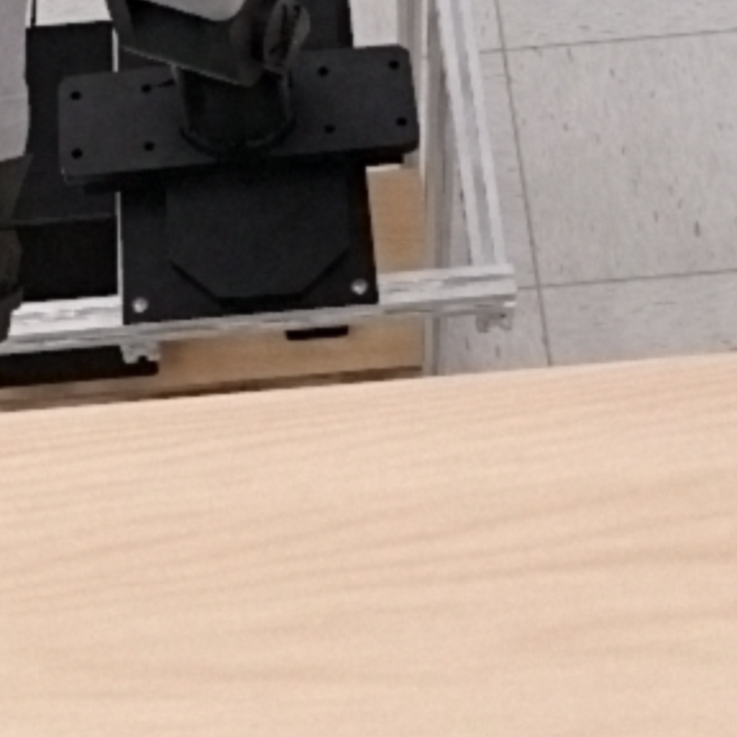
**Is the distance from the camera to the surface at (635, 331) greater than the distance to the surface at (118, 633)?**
Yes.

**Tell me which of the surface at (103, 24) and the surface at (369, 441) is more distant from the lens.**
Probably the surface at (103, 24).

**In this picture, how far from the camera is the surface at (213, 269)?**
Estimated at 3.0 ft.

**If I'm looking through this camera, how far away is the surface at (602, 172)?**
5.8 ft or so.

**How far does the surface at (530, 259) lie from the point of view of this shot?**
It's about 5.7 ft away.

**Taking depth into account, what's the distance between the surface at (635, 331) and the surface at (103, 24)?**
Looks like 2.0 ft.

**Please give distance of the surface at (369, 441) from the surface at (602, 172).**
The distance is about 4.7 ft.

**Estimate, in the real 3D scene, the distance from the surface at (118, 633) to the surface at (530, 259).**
Just about 4.6 ft.

